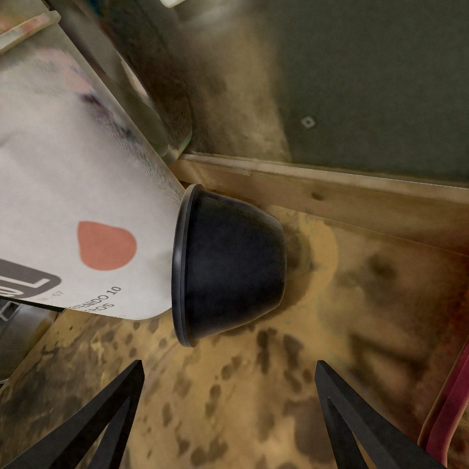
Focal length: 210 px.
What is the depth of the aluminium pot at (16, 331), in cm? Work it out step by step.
Physical span ≈ 13.4 cm
Opposite edges: (11, 321), (33, 335)
Apparent span = √((33 − 11)² + (335 − 321)²) = 26 px
Depth = focal length × physical span ÷ apparent span = 210 × 13.4 ÷ 26 = 108.2 cm
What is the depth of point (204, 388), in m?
0.215
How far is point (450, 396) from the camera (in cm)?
10.2
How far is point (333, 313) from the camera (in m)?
0.204
